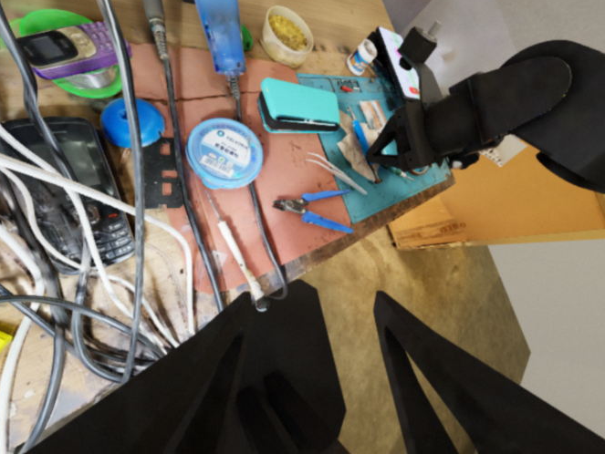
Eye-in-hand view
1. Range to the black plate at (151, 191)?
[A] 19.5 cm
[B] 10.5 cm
A
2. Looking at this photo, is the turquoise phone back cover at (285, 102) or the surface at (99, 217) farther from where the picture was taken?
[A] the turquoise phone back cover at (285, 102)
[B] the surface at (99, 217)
A
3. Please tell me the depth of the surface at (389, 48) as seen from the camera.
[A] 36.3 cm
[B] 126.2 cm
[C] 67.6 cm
A
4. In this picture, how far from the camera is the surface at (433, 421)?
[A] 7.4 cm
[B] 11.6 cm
A
